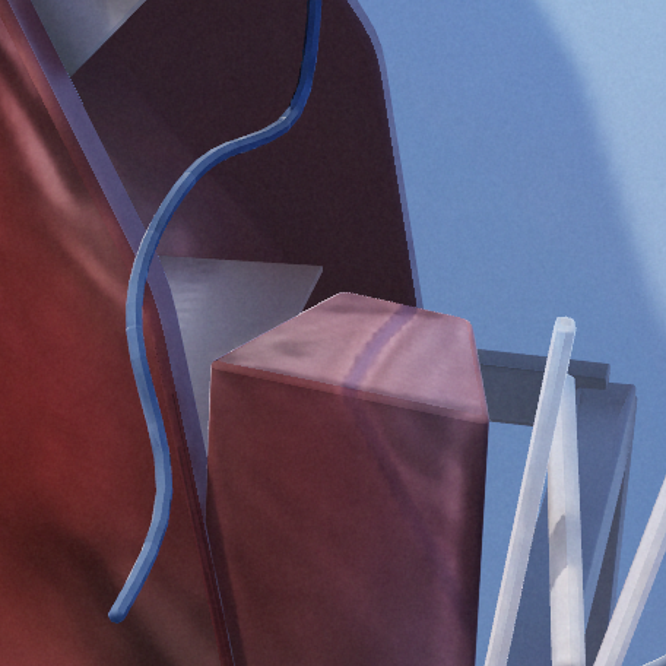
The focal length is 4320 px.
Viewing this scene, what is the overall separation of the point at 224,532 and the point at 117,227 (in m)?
0.108

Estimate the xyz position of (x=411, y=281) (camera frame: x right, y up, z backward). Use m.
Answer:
(0.035, 0.023, -1.911)

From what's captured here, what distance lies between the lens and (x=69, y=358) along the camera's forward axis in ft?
4.603

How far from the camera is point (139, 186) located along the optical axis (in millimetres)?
1915

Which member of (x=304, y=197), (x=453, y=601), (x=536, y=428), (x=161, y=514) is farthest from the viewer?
(x=304, y=197)

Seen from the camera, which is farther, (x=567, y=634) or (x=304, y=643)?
(x=304, y=643)

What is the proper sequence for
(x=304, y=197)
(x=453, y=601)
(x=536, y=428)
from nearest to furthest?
(x=536, y=428)
(x=453, y=601)
(x=304, y=197)

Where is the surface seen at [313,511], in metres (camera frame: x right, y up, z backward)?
(-0.006, -0.058, -1.409)

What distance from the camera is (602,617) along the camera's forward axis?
193.5 cm

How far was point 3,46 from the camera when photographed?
137.8 centimetres

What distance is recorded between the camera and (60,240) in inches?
54.83

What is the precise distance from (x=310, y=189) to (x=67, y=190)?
0.523 m

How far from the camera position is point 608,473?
1.789 meters

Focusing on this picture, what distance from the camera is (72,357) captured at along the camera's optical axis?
1.403 meters

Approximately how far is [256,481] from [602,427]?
1.525ft

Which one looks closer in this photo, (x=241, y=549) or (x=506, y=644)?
(x=506, y=644)

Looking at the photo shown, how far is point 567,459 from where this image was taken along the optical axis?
121.1 cm

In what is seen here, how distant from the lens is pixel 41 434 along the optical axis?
141.1 centimetres

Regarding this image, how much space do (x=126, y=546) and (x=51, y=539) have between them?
2.5cm

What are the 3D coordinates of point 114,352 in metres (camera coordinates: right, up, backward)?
(-0.071, -0.006, -1.401)

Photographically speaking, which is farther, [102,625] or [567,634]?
[102,625]

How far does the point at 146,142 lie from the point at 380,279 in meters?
0.120

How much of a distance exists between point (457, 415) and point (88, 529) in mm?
129
